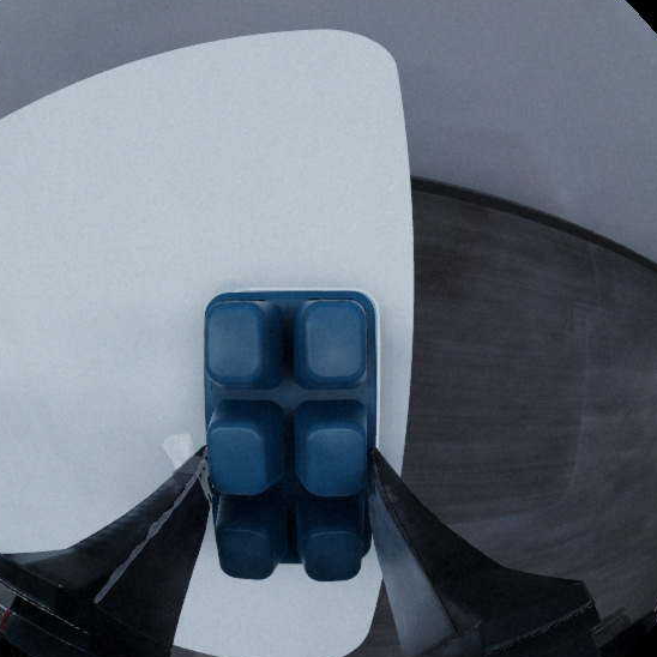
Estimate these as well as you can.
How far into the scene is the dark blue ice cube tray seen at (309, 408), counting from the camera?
I'd say 0.103 m.
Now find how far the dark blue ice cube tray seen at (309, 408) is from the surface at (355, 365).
~0.024 m
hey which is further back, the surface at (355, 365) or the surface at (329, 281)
The surface at (329, 281) is further away.
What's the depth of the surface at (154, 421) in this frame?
The depth is 0.132 m.
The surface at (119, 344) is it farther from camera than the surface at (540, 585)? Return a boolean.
True
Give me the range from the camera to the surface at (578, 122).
It's about 0.409 m away.
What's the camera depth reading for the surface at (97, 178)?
0.144 m.
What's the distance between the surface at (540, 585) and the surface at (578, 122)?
They're about 0.776 m apart.
